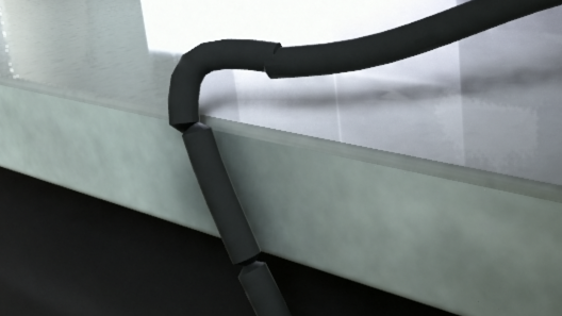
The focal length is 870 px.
Query: Range to the surface at column 458, row 198? Round it.
Result: 18 cm.
Query: Range to the surface at column 286, row 229? Round it.
Result: 22 cm.
Query: Range to the surface at column 478, row 199? Round it.
Result: 18 cm.
Query: Range to the surface at column 230, row 122? Round it.
Result: 23 cm.
